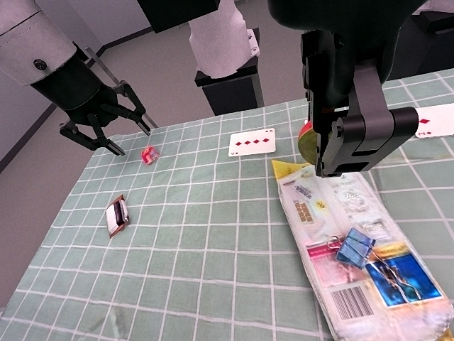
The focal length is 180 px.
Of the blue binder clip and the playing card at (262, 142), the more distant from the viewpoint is the playing card.
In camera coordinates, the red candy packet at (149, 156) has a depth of 41.3 cm.
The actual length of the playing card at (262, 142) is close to 8.6 cm.
